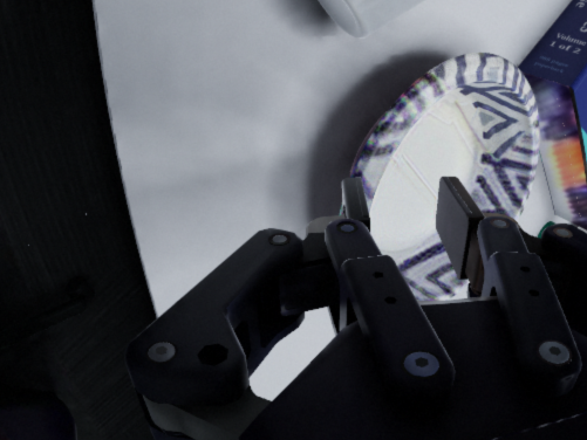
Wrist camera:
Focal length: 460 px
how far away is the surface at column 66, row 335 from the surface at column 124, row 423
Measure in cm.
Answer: Around 41.6cm, point to point.
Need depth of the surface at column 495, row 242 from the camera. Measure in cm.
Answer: It's about 11.3cm away.
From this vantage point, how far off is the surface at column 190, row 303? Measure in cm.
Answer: 9.7cm from the camera.
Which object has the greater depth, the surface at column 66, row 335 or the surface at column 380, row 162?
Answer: the surface at column 66, row 335
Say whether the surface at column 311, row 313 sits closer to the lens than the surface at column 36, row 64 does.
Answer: Yes
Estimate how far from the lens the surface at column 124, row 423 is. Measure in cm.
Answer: 130.0cm, roughly.
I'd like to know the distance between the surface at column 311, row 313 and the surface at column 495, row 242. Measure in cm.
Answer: ~17.2cm
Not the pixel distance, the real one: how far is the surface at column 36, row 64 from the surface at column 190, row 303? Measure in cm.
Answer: Straight line: 88.6cm.
